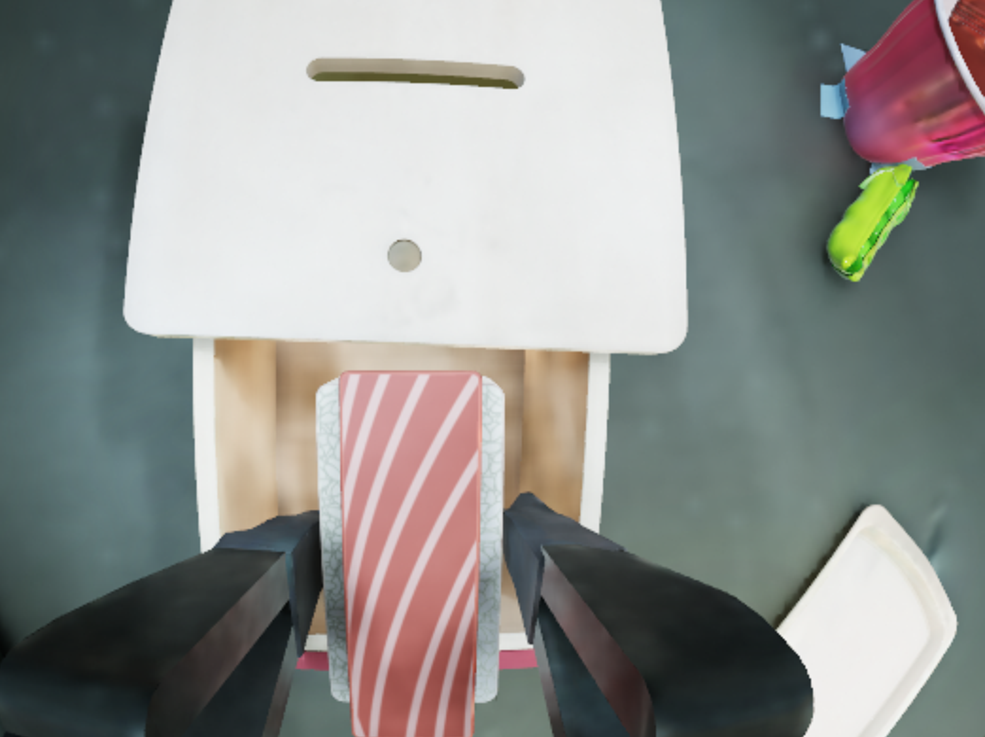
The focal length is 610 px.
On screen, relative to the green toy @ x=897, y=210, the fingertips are lower.
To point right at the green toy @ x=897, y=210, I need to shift 24.8 cm right and 6.0 cm up.
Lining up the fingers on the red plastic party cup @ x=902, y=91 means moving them 23.6 cm right and 12.2 cm up.
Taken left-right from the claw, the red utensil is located 22.6 cm right.
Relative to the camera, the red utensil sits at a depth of 14.5 cm.
